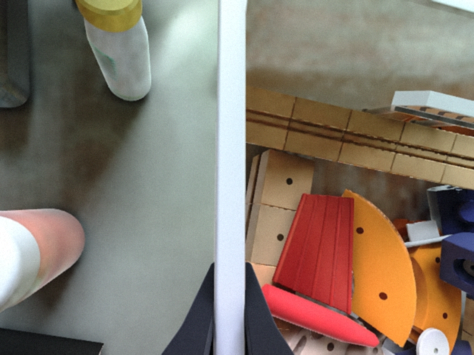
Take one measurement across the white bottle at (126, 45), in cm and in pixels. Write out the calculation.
Real size ≈ 4.4 cm
Opposite edges: (93, 52), (147, 42)
Apparent size = √((147 − 93)² + (52 − 42)²) = 55 px
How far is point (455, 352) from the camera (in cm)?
19.4
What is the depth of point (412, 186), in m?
0.234
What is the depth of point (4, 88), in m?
0.224
